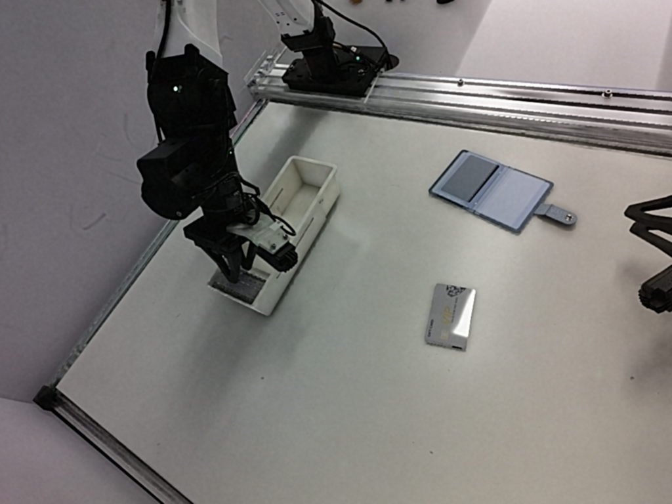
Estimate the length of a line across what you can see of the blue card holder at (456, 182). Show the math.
Real size: about 21.1 cm
Edges: (442, 172), (574, 222)
Size in the image = sqrt((574 - 442)^2 + (222 - 172)^2) = 141 px
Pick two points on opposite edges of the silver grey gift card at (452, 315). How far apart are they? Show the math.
Real size: about 5.4 cm
Edges: (429, 311), (470, 318)
Size in the image = sqrt((470 - 429)^2 + (318 - 311)^2) = 42 px
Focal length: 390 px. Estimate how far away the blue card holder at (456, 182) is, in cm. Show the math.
Depth = focal length * real size / size in the image = 390 * 21.1 / 141 = 58.4 cm
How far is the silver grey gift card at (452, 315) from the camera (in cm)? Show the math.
Depth = focal length * real size / size in the image = 390 * 5.4 / 42 = 50.1 cm
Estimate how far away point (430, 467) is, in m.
0.458
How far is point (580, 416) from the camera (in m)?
0.443
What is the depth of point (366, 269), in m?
0.613
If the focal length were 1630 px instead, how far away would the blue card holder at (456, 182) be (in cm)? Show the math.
Depth = focal length * real size / size in the image = 1630 * 21.1 / 141 = 243.9 cm
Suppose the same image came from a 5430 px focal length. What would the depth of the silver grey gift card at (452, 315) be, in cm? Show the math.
Depth = focal length * real size / size in the image = 5430 * 5.4 / 42 = 698.1 cm
